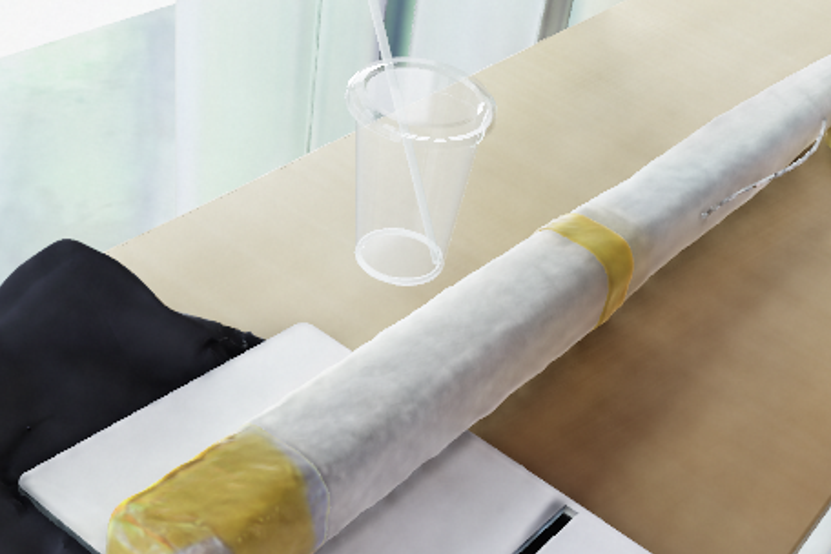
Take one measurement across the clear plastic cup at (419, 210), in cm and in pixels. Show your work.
Physical size ≈ 6.6 cm
Opposite edges: (355, 199), (457, 217)
Apparent size = √((457 − 355)² + (217 − 199)²) = 104 px
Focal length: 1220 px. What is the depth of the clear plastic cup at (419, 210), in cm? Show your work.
Depth = focal length × physical size ÷ apparent size = 1220 × 6.6 ÷ 104 = 77.4 cm
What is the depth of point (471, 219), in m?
0.897
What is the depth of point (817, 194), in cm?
103.5
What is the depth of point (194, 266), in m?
0.790
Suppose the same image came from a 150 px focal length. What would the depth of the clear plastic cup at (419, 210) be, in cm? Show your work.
Depth = focal length × physical size ÷ apparent size = 150 × 6.6 ÷ 104 = 9.5 cm
